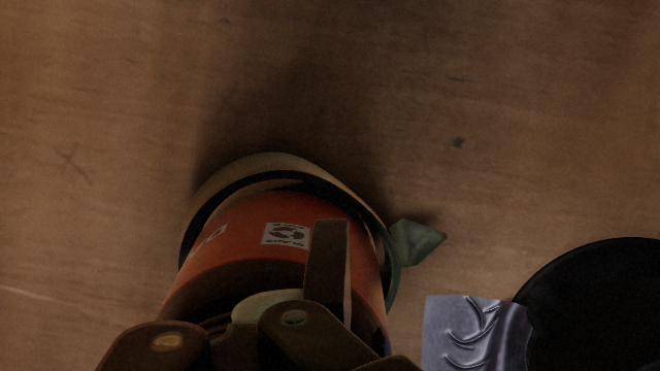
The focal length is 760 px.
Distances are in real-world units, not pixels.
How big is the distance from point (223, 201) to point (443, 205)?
0.087m

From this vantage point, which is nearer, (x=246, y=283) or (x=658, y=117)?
(x=246, y=283)

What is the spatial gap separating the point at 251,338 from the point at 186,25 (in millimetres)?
191

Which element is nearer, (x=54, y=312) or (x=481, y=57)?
(x=481, y=57)

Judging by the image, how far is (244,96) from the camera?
0.293 m

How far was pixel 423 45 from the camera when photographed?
0.287m

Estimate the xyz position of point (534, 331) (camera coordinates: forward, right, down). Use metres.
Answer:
(0.308, 0.083, 0.059)

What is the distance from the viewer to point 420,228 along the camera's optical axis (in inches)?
11.63

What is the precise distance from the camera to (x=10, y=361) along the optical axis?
32.3 centimetres

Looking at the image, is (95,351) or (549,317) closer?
(549,317)

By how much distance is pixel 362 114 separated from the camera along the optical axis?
0.294 m

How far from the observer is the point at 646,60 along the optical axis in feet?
0.945

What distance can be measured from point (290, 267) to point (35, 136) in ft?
0.474

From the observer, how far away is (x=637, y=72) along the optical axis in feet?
0.950

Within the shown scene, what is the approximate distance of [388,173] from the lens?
0.986 feet

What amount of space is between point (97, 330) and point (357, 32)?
0.537 feet

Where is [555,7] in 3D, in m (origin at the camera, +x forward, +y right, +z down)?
(0.283, 0.084, -0.066)
